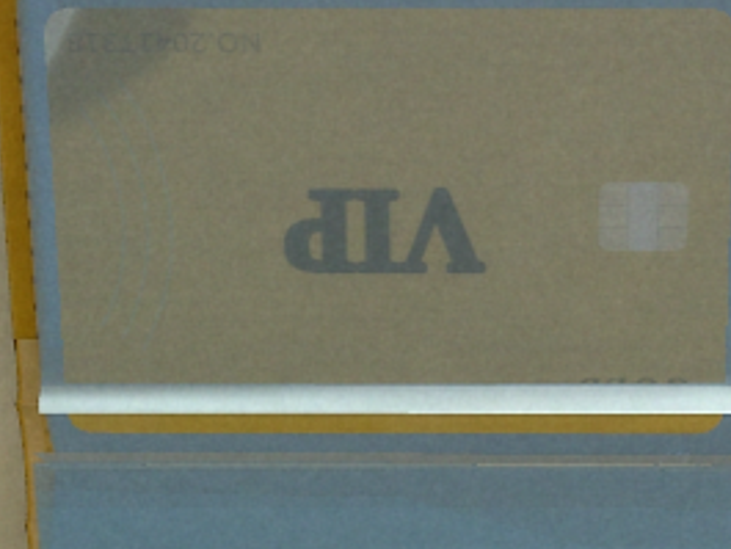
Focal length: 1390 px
Q1. Roughly how far is the gold credit card at pixel 478,426 from the surface at 153,428 in the actual scene? (in inches)
A1. The gold credit card at pixel 478,426 and the surface at 153,428 sit about 1.7 inches from each other.

Q2. Quick sanity check: the surface at 271,423 more than 4.8 inches out from the camera?
A2. Yes.

Q3. Depth to the gold credit card at pixel 478,426, please. (in inches)
A3. The distance between the lens and the gold credit card at pixel 478,426 is 7.1 inches.

Q4. Find the depth of the surface at 17,114. (in inches)
A4. The z-distance from the camera to the surface at 17,114 is 7.3 inches.

Q5. the depth at the surface at 1,31? (in inches)
A5. The depth of the surface at 1,31 is 7.3 inches.

